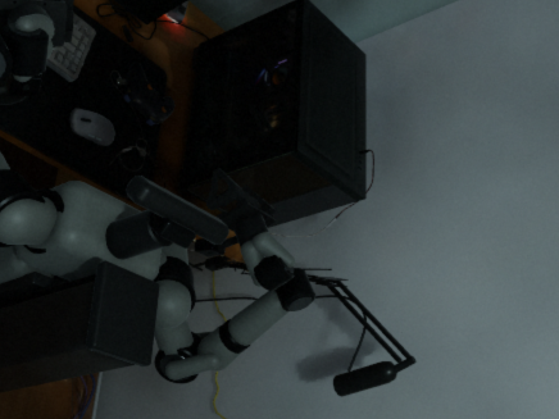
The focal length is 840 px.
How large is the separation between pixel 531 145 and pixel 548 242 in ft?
0.870

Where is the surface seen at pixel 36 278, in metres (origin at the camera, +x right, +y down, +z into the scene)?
(-0.365, 0.104, 1.273)

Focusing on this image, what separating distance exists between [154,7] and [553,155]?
101.8cm

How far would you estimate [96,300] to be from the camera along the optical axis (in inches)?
45.67

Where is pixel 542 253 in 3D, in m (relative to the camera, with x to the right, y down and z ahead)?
(0.591, 0.098, 1.848)

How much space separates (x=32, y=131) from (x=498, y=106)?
3.673 feet

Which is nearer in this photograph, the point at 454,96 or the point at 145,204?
the point at 145,204

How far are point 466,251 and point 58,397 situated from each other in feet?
4.358

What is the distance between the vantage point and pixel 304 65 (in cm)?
197.2

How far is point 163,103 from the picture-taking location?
2.041 m

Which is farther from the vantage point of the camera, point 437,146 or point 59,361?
point 437,146

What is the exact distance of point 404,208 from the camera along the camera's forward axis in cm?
214.9

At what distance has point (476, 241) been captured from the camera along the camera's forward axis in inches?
77.59

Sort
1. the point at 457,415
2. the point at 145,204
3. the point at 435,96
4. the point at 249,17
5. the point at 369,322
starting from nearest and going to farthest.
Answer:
the point at 145,204, the point at 457,415, the point at 369,322, the point at 435,96, the point at 249,17

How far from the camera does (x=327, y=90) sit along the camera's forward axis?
6.654 feet

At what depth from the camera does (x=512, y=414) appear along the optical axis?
173.9 centimetres

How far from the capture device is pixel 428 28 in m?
2.359
